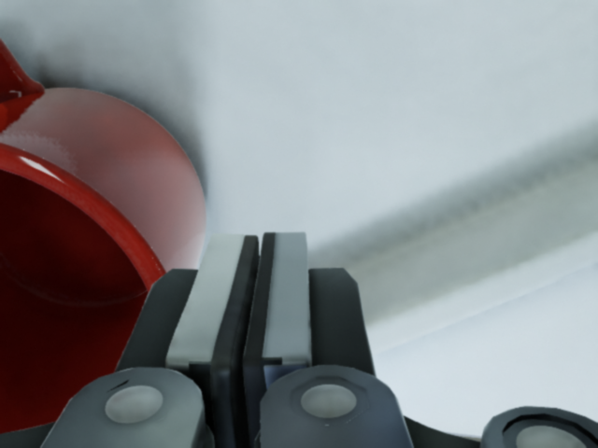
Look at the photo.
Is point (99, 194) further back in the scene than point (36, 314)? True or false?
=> False.
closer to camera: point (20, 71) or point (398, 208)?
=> Point (20, 71).
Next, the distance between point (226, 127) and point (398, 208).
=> About 6.2 cm.
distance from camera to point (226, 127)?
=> About 20.4 cm.
